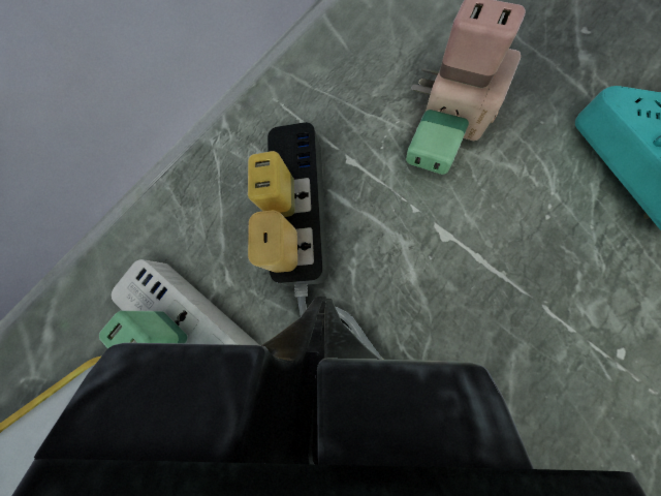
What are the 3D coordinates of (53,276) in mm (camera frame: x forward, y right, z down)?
(309, -324, 33)

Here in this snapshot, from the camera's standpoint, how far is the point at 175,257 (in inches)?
11.43

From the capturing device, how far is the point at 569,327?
0.727 feet

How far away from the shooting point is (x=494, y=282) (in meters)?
0.24

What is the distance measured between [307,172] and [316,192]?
0.02 meters

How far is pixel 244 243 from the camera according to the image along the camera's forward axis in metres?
0.28

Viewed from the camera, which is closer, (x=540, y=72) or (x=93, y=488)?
(x=93, y=488)

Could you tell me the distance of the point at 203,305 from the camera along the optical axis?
0.26 meters

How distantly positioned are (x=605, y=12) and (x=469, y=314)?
0.35 meters

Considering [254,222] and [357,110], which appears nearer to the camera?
[254,222]

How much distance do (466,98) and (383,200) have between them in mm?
108

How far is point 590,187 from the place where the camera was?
242 millimetres

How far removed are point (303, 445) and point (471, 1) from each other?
263mm

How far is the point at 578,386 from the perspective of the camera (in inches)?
8.35

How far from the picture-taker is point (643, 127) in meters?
0.21

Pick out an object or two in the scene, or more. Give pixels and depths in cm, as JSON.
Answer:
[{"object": "yellow plug", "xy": [280, 193], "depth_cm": 20.6}, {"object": "green plug", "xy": [437, 151], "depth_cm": 23.4}, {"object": "pink cube socket", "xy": [454, 96], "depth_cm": 22.3}, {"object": "pink plug", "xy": [471, 26], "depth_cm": 17.6}, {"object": "black power strip", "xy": [312, 248], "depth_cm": 23.6}, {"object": "yellow-orange plug", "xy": [266, 243], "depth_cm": 19.8}]

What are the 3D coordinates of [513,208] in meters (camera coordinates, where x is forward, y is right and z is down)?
(0.248, 0.172, -0.037)

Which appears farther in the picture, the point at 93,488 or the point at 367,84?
the point at 367,84
